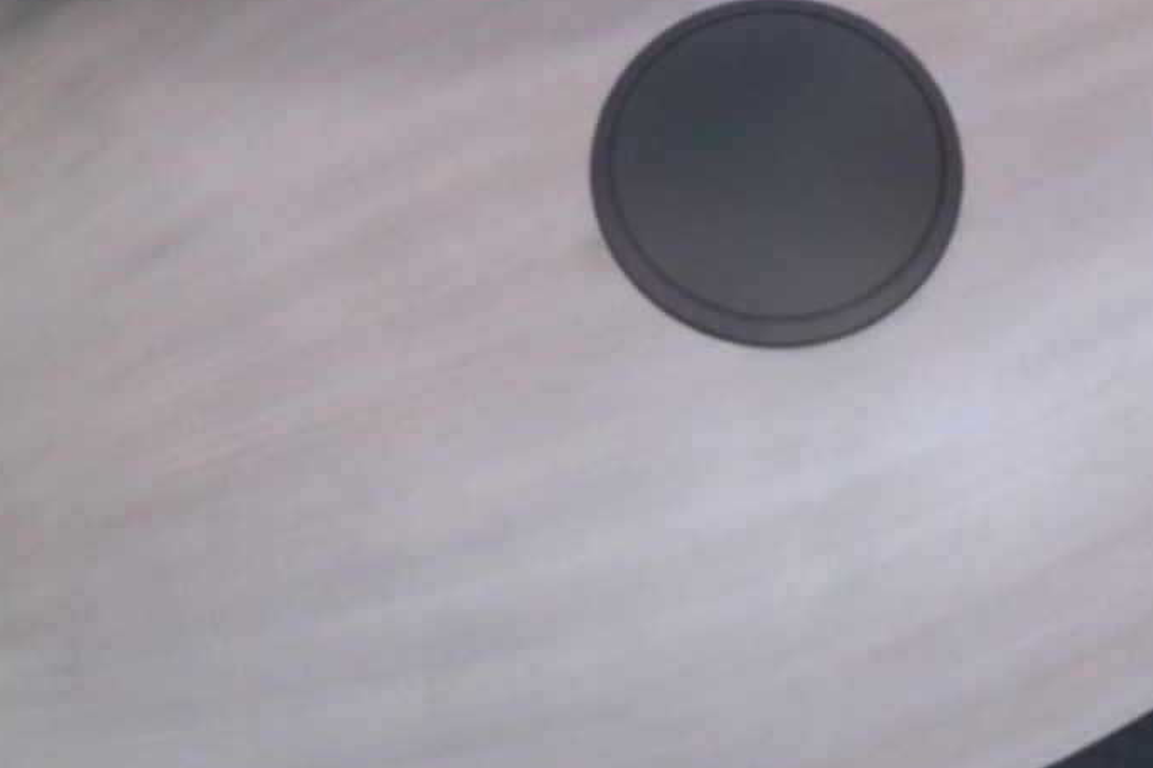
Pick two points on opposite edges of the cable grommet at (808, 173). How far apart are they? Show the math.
Real size: about 4.9 cm
Endpoints: (589, 173), (963, 173)
Size in pixels = 963 - 589 = 374 px
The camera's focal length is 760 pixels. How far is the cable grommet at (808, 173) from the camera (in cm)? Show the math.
Distance = focal length * real size / size in pixels = 760 * 4.9 / 374 = 10.0 cm
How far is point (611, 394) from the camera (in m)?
0.094
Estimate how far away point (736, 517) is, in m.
0.088
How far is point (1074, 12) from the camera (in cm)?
9.6
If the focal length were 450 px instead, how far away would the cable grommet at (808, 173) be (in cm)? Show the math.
Distance = focal length * real size / size in pixels = 450 * 4.9 / 374 = 5.9 cm
